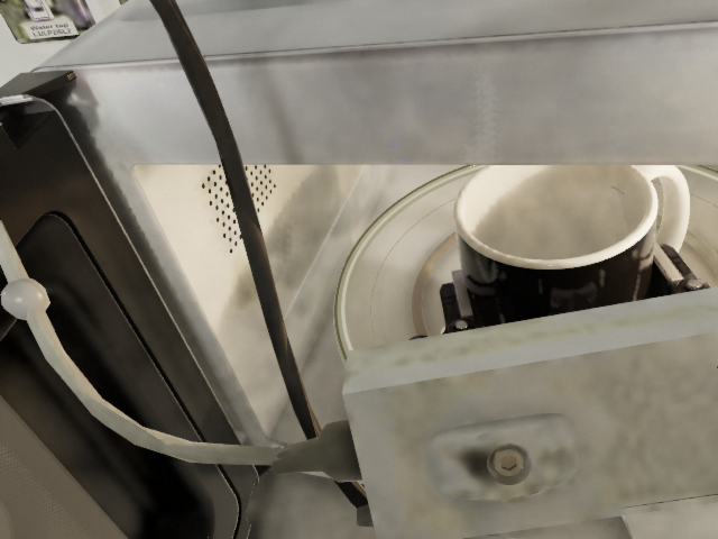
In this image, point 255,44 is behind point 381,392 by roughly seven centimetres.
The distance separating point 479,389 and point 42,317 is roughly ten centimetres.
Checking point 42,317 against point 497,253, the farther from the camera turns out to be point 497,253.
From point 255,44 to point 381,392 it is twelve centimetres.
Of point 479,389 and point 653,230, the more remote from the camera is point 653,230.
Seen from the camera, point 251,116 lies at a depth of twenty centimetres.
